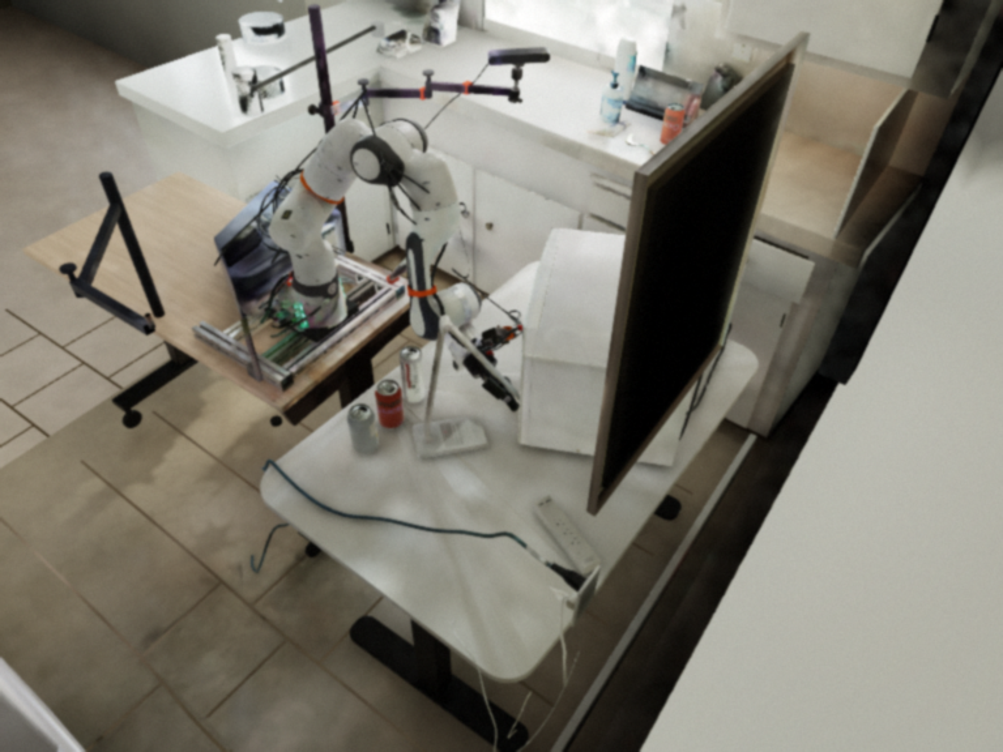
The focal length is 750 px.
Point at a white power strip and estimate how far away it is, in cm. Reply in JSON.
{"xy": [579, 555], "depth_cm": 160.3}
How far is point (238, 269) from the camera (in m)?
2.099
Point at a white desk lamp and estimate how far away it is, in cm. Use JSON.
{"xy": [444, 443], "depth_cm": 184.0}
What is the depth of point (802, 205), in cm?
230.3
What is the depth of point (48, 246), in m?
2.390
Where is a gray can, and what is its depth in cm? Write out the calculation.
Pixel: (370, 443)
Edge pixels: (358, 403), (366, 452)
Span in pixels = sqrt((366 - 358)^2 + (452 - 403)^2) = 50 px
Physical span ≈ 12.5 cm
Distance from the camera = focal length * physical span / span in pixels = 750 * 12.5 / 50 = 187.5 cm
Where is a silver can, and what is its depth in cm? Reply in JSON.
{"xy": [414, 375], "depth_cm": 188.4}
